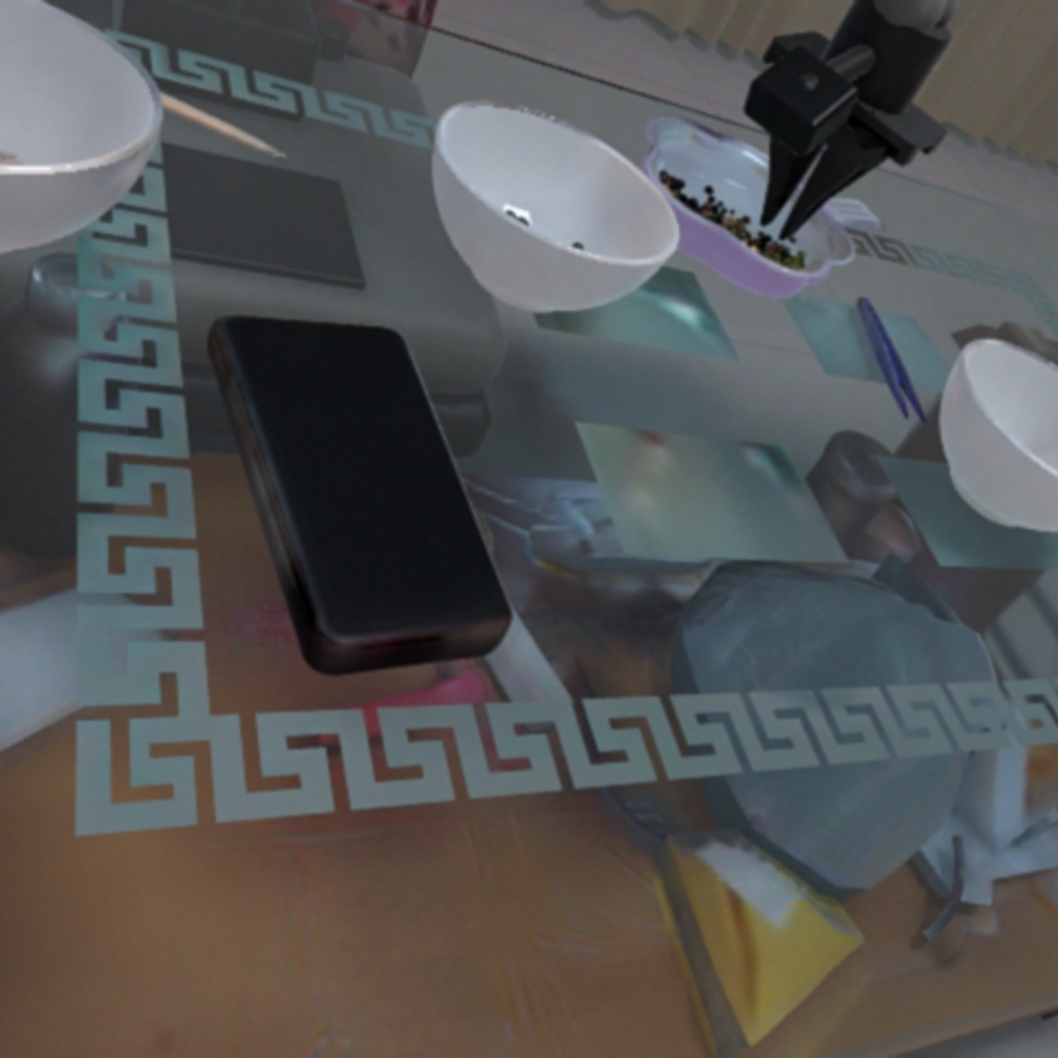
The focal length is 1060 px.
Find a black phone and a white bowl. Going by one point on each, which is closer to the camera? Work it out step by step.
Black phone: at (329, 433), depth ≈ 37.5 cm
White bowl: at (563, 164), depth ≈ 53.9 cm
Compare the depths: 37.5 < 53.9
Closer: black phone
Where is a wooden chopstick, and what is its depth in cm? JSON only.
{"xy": [186, 109], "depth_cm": 48.7}
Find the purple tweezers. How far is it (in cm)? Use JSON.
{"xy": [869, 314], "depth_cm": 66.2}
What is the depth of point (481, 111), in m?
0.50
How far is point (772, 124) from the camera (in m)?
0.53
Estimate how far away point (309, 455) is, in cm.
36.4
